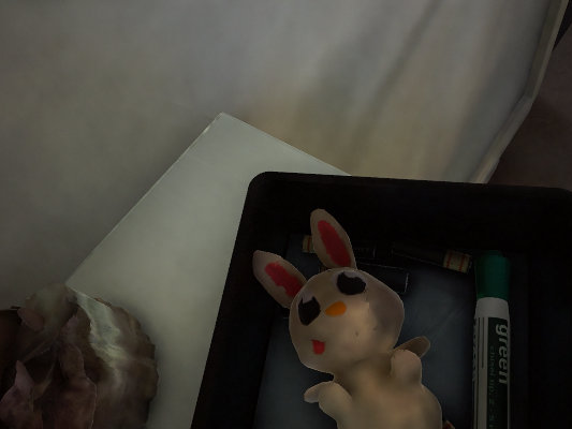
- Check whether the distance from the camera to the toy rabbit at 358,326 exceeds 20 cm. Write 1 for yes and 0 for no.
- 1
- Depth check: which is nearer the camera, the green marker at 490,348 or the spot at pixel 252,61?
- the green marker at 490,348
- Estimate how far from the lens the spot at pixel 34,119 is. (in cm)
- 28.4 cm
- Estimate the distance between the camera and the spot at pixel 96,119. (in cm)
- 31.6 cm
